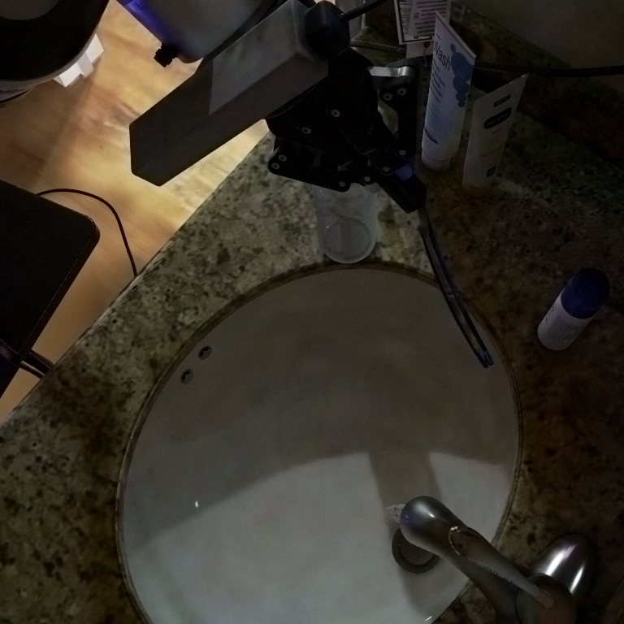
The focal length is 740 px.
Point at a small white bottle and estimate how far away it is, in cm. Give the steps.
Location: (556, 318)
Edge pixels: (546, 314), (577, 335)
Apparent size = √((577 - 546)² + (335 - 314)²) = 37 px
Physical size ≈ 3.4 cm
Distance from the camera = focal length × physical size / apparent size = 740 × 3.4 / 37 = 68.0 cm
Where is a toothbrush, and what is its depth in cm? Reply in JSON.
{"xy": [426, 231], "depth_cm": 53.3}
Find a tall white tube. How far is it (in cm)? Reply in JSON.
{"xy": [446, 49], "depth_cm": 65.8}
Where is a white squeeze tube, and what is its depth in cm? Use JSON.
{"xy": [496, 108], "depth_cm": 67.0}
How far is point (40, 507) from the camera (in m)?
0.688
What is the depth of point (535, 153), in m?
0.815
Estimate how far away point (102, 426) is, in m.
0.714
